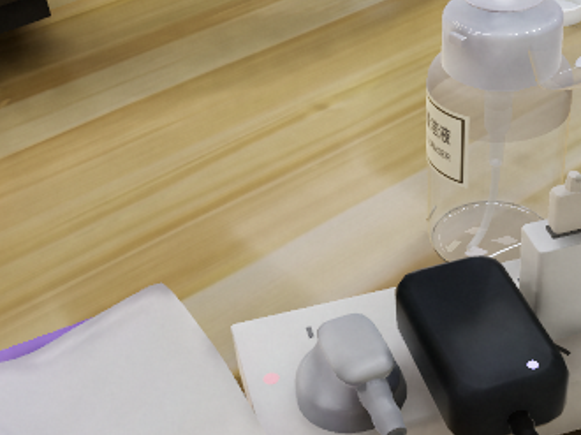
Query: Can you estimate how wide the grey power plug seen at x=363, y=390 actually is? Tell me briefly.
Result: Close to 1.5 inches.
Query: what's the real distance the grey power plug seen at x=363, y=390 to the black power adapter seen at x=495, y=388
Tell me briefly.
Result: roughly 1.6 inches
